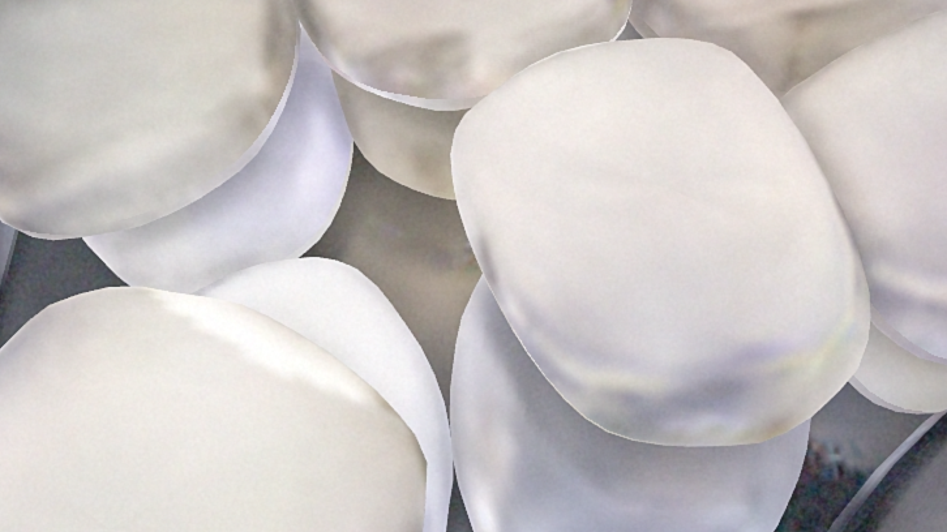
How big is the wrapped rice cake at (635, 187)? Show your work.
Physical span ≈ 9.6 cm
Edge pixels: (566, 49), (763, 441)
Apparent span = √((763 − 566)² + (441 − 49)²) = 439 px
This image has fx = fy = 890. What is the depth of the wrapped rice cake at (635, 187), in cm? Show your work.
Depth = focal length × physical span ÷ apparent span = 890 × 9.6 ÷ 439 = 19.5 cm
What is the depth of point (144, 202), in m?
0.200
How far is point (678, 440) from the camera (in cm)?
18.1
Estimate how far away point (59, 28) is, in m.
0.194
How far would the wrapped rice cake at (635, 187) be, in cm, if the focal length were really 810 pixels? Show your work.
Depth = focal length × physical span ÷ apparent span = 810 × 9.6 ÷ 439 = 17.7 cm
